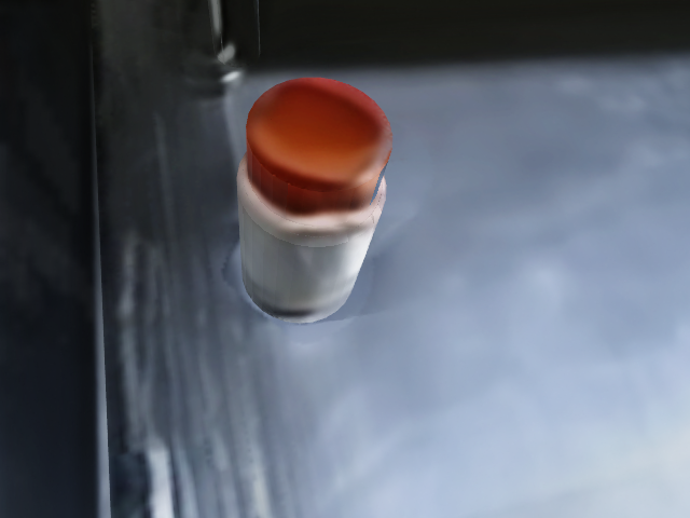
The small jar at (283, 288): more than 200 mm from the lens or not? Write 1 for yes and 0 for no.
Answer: 0
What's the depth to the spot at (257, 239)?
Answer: Its depth is about 154 mm.
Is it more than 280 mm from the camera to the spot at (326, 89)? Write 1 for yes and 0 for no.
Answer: 0
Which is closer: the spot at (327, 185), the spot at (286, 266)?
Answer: It looks like the spot at (327, 185) is nearer.
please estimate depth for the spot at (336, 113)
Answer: Close to 141 mm.
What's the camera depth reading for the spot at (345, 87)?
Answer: That's 146 mm.
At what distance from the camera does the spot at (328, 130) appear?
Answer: 138 mm, roughly.
